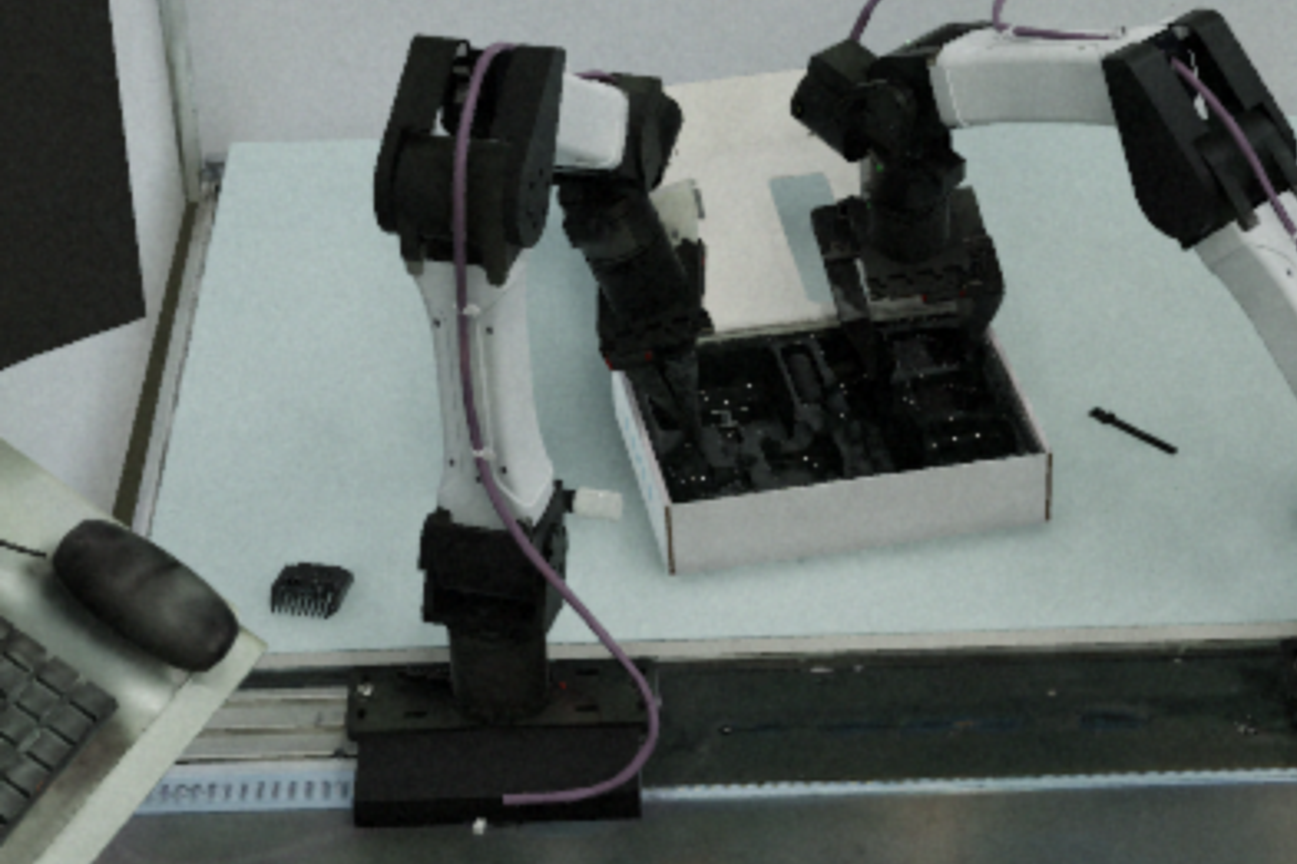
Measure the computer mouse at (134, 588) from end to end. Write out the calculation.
Actual span ≈ 10.4 cm
Endpoints: (61, 539), (229, 652)
Apparent span = √((229 - 61)² + (652 - 539)²) = 202 px
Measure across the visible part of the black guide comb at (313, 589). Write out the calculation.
Actual span ≈ 5.3 cm
Endpoints: (271, 587), (346, 592)
Apparent span = √((346 - 271)² + (592 - 587)²) = 75 px
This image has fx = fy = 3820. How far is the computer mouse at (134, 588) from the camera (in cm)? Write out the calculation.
Distance from the camera = focal length × actual span / apparent span = 3820 × 10.4 / 202 = 196.7 cm
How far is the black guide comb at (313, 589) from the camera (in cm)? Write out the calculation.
Distance from the camera = focal length × actual span / apparent span = 3820 × 5.3 / 75 = 269.9 cm
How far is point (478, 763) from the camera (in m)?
2.42
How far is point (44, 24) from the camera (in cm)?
189.4
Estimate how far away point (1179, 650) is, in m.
2.57
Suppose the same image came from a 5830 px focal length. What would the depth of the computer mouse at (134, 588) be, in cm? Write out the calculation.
Distance from the camera = focal length × actual span / apparent span = 5830 × 10.4 / 202 = 300.2 cm
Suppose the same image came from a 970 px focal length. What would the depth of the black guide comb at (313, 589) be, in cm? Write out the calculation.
Distance from the camera = focal length × actual span / apparent span = 970 × 5.3 / 75 = 68.5 cm
